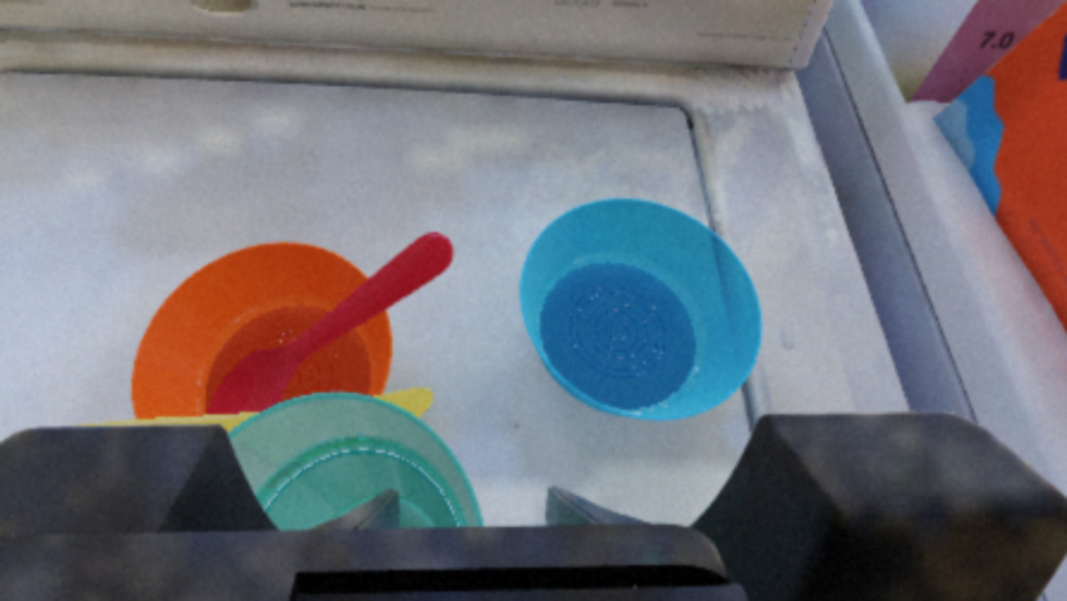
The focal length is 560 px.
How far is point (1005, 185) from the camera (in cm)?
35.7
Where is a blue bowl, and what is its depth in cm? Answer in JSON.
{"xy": [656, 338], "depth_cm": 32.0}
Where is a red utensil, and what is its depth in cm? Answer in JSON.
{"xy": [252, 386], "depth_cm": 29.6}
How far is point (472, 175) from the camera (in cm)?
37.8
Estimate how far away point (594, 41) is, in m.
0.40
